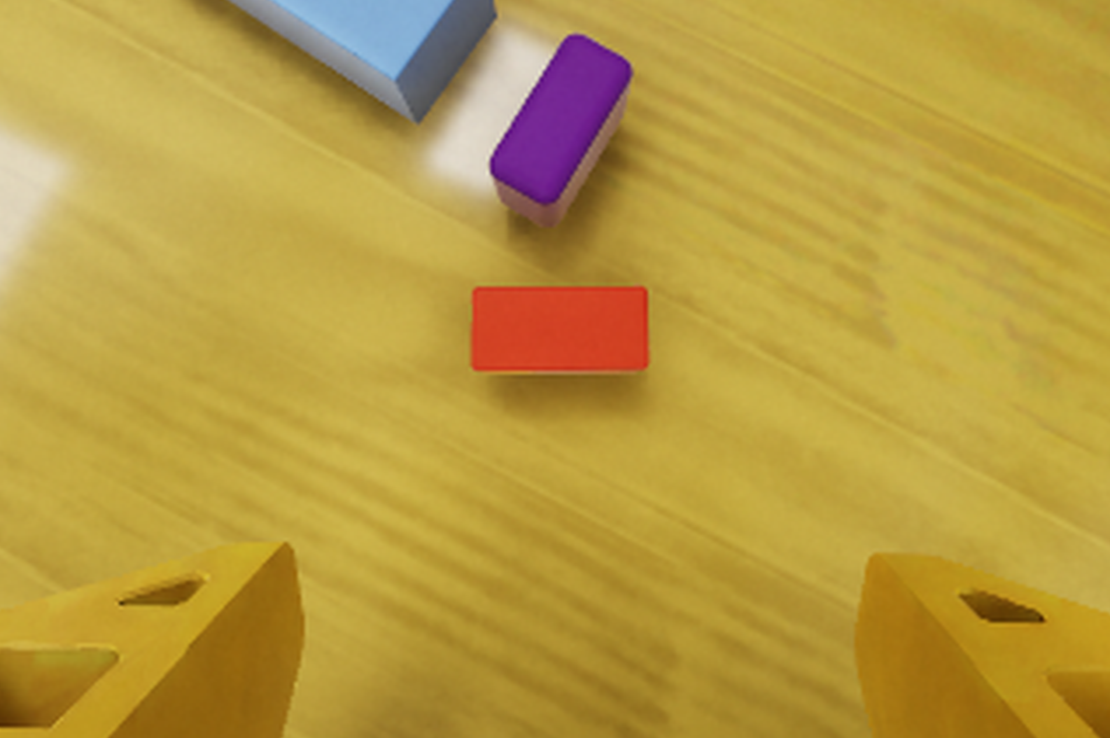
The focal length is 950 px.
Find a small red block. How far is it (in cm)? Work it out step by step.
Position in the image: (597, 316)
Edges: (469, 330), (647, 330)
Size in the image = 647 - 469 = 178 px
Actual size: about 2.9 cm
Depth = focal length * actual size / size in the image = 950 * 2.9 / 178 = 15.5 cm
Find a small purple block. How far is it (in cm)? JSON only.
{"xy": [558, 141], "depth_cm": 15.9}
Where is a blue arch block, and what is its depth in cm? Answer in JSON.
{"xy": [397, 47], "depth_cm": 16.2}
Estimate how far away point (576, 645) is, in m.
0.174
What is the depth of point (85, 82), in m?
0.191
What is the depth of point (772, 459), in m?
0.180
